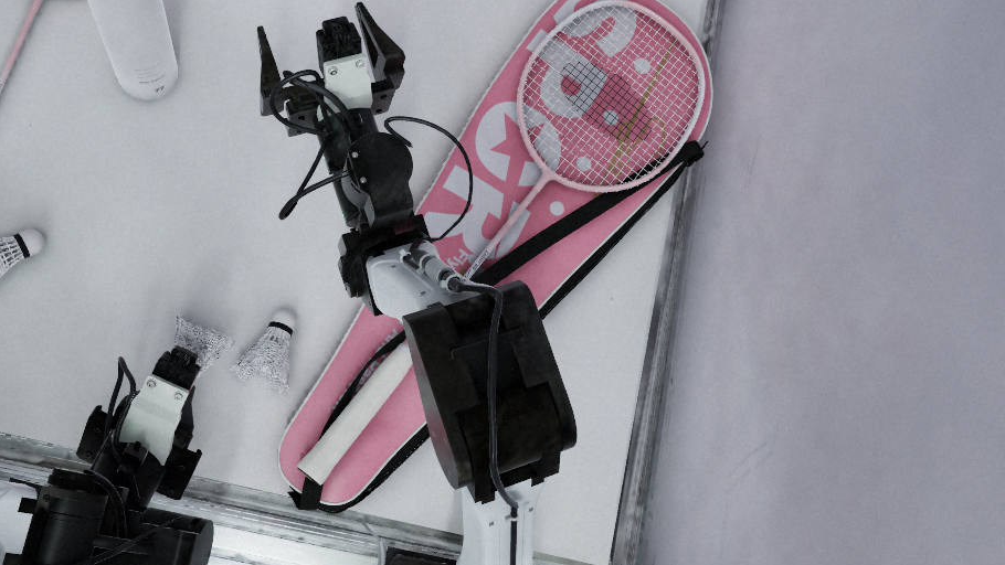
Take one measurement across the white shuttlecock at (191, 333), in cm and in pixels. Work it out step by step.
True size ≈ 5.6 cm
Edge pixels: (176, 316), (216, 360)
Size in the image = √((216 - 176)² + (360 - 316)²) = 59 px
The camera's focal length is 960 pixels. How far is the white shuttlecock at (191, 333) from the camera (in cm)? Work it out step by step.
Depth = focal length · true size / size in the image = 960 · 5.6 / 59 = 91.1 cm
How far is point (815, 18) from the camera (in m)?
0.96
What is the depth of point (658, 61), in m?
1.12
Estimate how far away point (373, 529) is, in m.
1.01
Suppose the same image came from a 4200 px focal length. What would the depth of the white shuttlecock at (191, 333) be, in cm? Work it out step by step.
Depth = focal length · true size / size in the image = 4200 · 5.6 / 59 = 398.6 cm
